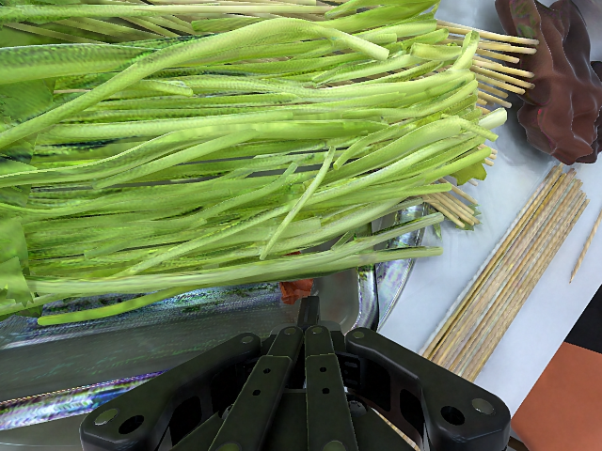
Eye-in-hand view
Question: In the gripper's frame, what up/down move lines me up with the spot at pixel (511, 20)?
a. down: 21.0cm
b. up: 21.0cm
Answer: b

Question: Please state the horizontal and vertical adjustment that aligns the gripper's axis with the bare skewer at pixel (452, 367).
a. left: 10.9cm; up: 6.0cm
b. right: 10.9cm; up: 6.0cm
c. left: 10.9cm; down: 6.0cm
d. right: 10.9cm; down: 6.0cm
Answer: d

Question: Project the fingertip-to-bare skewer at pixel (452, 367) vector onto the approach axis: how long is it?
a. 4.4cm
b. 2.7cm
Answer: b

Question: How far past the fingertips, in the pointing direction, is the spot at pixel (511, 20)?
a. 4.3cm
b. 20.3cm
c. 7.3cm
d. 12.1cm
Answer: c

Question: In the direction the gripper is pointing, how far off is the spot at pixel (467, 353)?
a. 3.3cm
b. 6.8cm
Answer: a

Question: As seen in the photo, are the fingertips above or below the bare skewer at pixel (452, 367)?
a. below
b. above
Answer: b

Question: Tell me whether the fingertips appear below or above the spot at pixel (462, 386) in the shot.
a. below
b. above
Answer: b

